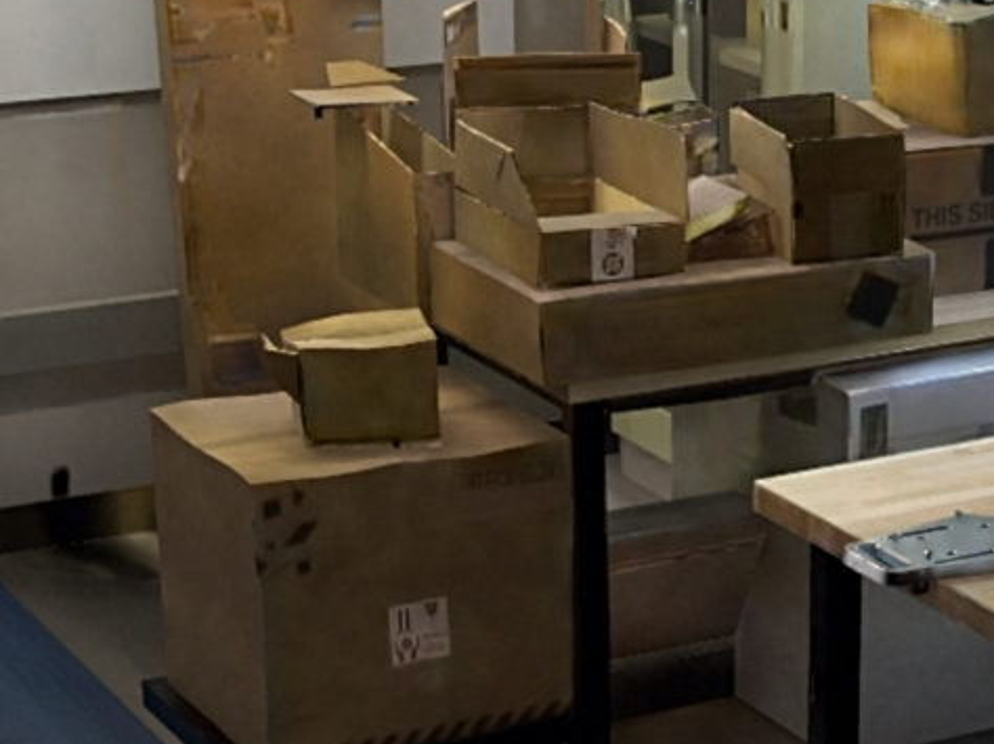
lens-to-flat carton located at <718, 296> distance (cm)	503
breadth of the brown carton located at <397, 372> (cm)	24
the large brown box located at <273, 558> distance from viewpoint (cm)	490
